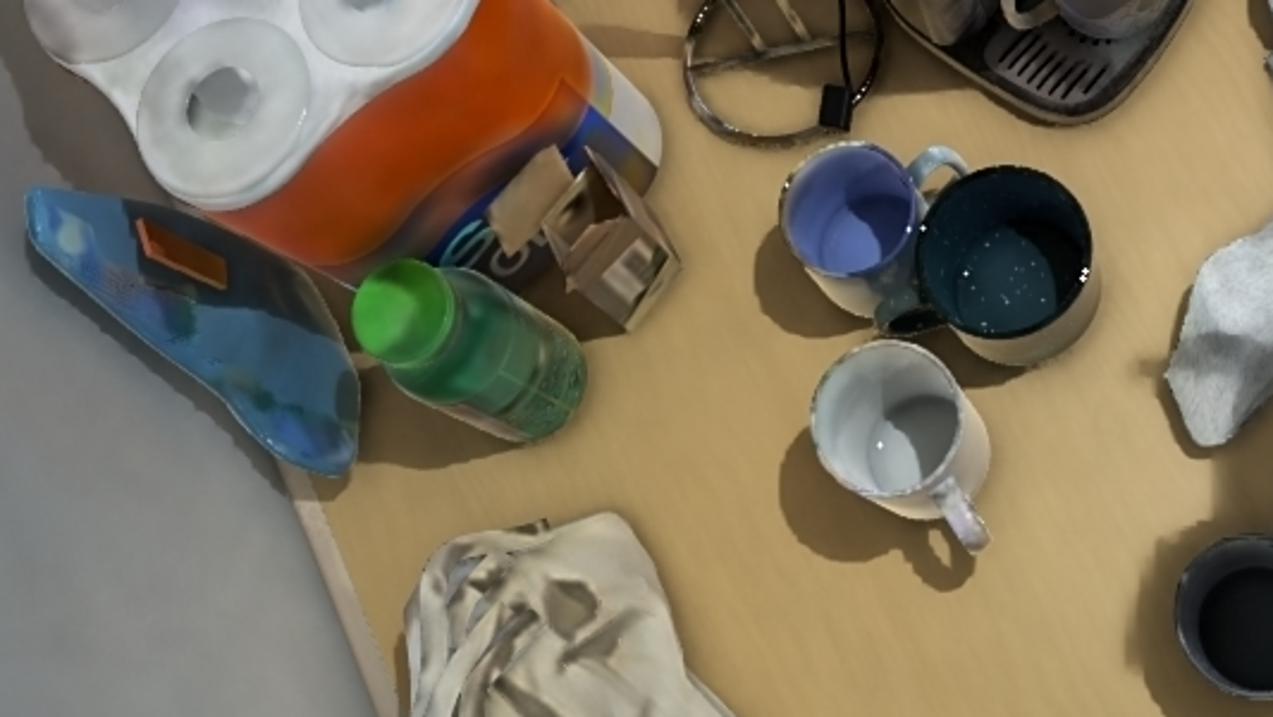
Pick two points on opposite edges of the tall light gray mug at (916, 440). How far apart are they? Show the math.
Physical span ≈ 8.7 cm
Endpoints: (881, 506), (951, 375)
Apparent span = √((951 − 881)² + (506 − 375)²) = 149 px
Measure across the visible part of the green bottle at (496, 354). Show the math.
Physical span ≈ 8.2 cm
Endpoints: (460, 420), (526, 303)
Apparent span = √((526 − 460)² + (420 − 303)²) = 134 px
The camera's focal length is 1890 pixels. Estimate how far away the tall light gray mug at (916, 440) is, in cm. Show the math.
Depth = focal length × physical span / apparent span = 1890 × 8.7 / 149 = 110.4 cm
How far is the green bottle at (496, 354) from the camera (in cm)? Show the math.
Depth = focal length × physical span / apparent span = 1890 × 8.2 / 134 = 115.7 cm
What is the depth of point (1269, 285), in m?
1.127
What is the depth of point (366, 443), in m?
1.271
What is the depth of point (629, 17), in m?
1.298
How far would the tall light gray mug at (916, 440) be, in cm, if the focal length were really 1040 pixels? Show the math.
Depth = focal length × physical span / apparent span = 1040 × 8.7 / 149 = 60.7 cm
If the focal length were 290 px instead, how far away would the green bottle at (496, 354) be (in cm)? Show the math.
Depth = focal length × physical span / apparent span = 290 × 8.2 / 134 = 17.7 cm
